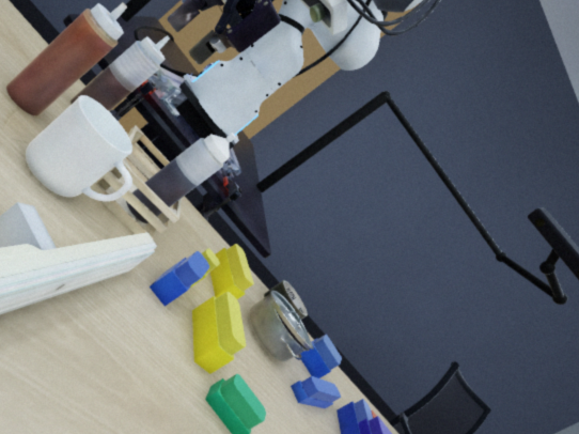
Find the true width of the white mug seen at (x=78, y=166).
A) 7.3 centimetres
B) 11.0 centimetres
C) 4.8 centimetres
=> B) 11.0 centimetres
